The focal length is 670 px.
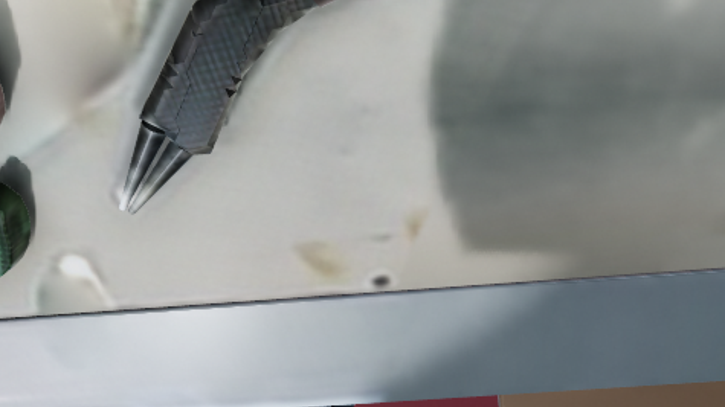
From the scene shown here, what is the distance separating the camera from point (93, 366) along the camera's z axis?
0.161m

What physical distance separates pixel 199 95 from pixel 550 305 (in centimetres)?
8.4

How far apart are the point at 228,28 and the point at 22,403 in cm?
11.7

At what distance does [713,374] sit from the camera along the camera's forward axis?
14.9 centimetres

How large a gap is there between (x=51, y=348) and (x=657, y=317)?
5.43 inches

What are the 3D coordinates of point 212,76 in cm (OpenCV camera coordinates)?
(-2.5, -2.1, 11.4)

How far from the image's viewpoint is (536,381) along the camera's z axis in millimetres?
154

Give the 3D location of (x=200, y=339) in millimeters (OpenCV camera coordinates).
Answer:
(-37, 31, 154)

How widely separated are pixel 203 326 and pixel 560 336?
0.263ft

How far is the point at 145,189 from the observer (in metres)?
0.129

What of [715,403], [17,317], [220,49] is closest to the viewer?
[220,49]

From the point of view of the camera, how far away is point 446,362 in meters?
0.153

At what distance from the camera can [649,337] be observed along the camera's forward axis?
0.145 m

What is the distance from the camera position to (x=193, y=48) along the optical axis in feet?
0.368

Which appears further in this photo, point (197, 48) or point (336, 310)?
point (336, 310)

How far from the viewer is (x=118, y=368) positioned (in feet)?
0.528

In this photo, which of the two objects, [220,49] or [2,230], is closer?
[220,49]
